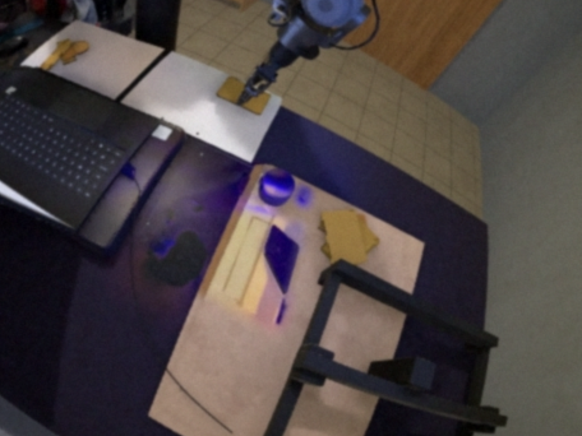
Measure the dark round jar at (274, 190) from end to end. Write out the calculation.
True size ≈ 6.6 cm
Endpoints: (268, 204), (284, 171)
Size in pixels = √((284 - 268)² + (204 - 171)²) = 37 px
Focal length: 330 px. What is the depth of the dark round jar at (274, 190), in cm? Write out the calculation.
Depth = focal length × true size / size in pixels = 330 × 6.6 / 37 = 58.9 cm
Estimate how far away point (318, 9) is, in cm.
40.9
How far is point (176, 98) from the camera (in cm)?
64.6
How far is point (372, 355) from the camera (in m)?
0.520
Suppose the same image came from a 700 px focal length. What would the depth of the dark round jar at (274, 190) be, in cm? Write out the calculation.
Depth = focal length × true size / size in pixels = 700 × 6.6 / 37 = 124.9 cm
